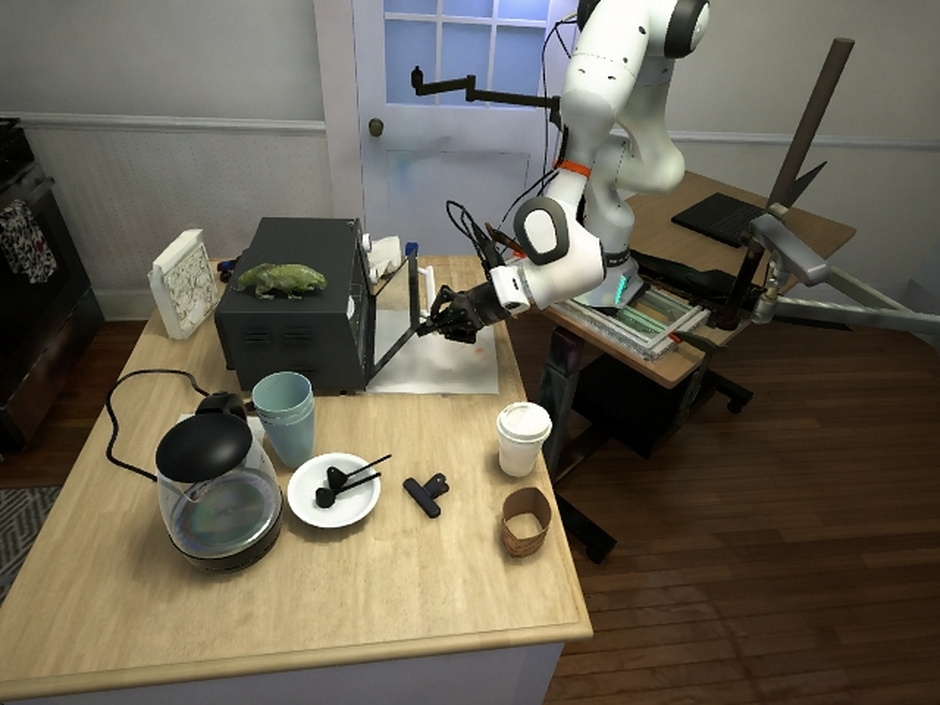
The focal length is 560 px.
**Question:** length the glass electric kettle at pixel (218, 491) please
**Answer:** About 22.3 cm

